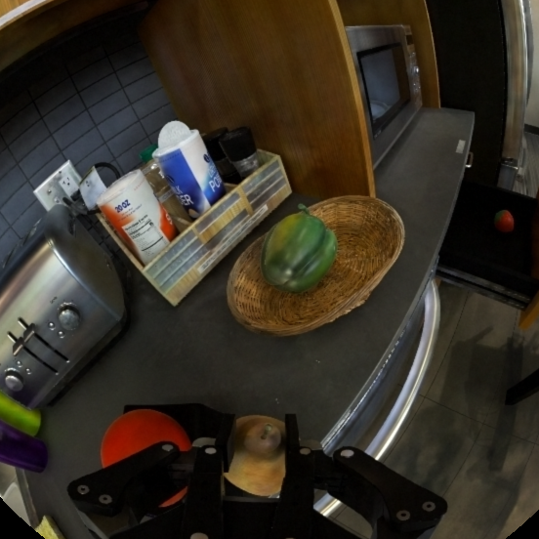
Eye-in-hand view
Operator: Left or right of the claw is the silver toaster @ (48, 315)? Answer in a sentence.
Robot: Relative to the end effector, the silver toaster @ (48, 315) falls on the left.
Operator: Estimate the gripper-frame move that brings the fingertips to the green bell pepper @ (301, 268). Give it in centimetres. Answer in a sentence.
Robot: The TCP reaches the green bell pepper @ (301, 268) after a tool-frame translation of 3.5 cm right, 10.3 cm up and 11.5 cm forward.
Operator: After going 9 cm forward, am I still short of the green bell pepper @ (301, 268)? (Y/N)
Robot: Y
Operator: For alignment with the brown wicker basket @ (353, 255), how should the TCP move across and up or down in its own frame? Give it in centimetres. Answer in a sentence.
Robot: Pointing the fingers straight at the brown wicker basket calls for a shift of 11.2 cm right and 12.1 cm up.
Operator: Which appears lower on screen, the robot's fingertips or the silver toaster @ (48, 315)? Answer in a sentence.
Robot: The robot's fingertips are lower in the picture.
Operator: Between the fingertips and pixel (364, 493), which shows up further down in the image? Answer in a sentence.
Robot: Pixel (364, 493) is further down in the image.
